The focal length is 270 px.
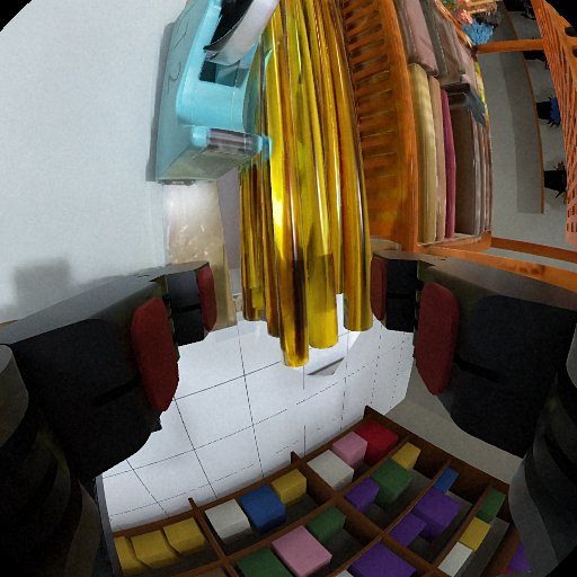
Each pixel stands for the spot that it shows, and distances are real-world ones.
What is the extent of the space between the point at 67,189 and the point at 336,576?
189.0 centimetres

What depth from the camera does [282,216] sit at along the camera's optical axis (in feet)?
0.526

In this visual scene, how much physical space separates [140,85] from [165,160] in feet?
0.252

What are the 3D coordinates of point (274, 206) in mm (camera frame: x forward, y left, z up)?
(163, 9, 52)

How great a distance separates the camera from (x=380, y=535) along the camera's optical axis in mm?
1029

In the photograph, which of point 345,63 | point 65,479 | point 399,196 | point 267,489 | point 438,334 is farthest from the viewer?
point 267,489

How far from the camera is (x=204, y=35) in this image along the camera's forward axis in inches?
4.00

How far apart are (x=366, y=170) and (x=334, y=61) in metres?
0.124

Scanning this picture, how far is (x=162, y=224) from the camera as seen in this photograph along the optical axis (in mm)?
177

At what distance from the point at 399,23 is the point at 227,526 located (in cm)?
211.1

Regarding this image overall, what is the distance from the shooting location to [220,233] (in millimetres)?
208

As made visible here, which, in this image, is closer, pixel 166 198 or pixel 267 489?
pixel 166 198

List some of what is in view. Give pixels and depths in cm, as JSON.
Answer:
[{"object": "gold roll", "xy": [282, 232], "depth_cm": 16.3}, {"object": "light blue tape dispenser", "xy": [191, 90], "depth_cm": 12.1}]

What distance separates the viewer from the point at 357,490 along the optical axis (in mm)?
1414

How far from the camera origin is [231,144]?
0.420 ft

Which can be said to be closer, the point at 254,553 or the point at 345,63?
the point at 345,63

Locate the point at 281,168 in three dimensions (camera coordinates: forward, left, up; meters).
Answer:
(0.153, 0.005, 0.074)

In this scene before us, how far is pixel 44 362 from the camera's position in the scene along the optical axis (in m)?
0.038
